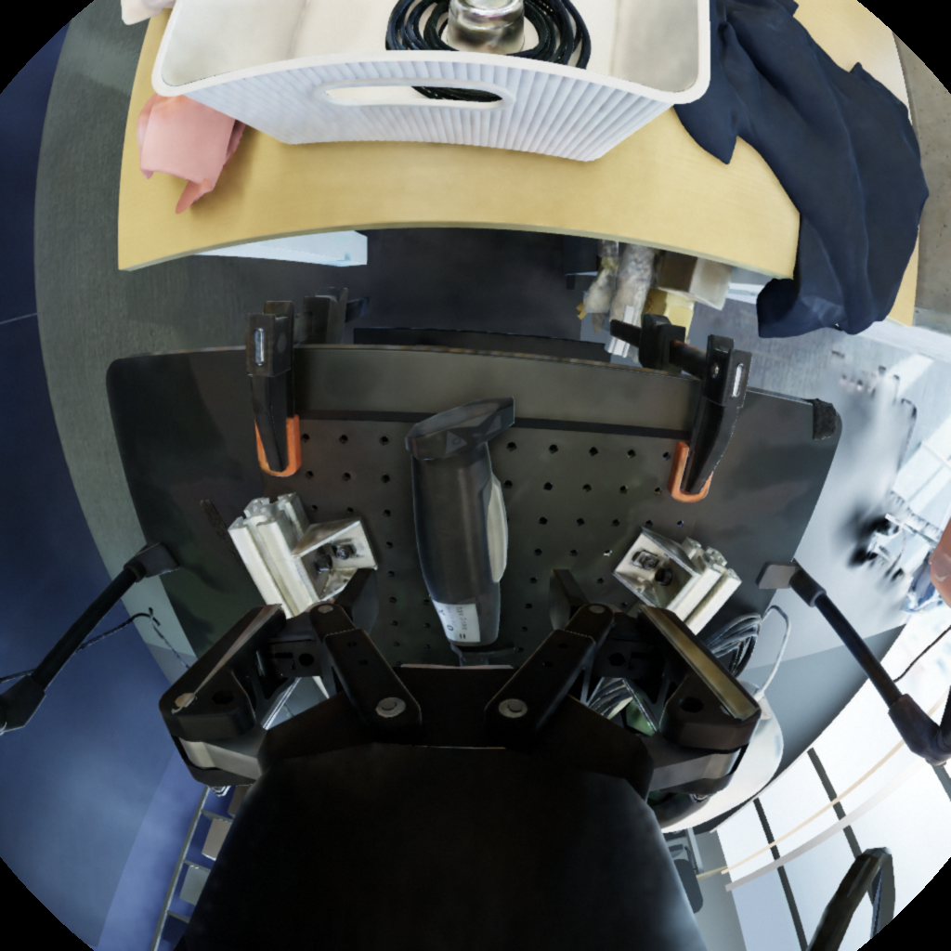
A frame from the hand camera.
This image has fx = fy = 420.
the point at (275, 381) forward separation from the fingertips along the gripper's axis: 46 millimetres.
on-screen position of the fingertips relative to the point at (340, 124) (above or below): Below.
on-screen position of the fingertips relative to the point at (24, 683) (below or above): Above.
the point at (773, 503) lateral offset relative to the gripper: Right: 247 millimetres.
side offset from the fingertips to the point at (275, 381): Left: 104 millimetres.
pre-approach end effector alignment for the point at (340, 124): Left: 88 millimetres, then up: 279 millimetres.
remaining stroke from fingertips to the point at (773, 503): 106 millimetres.
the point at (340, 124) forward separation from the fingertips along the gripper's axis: 80 millimetres.
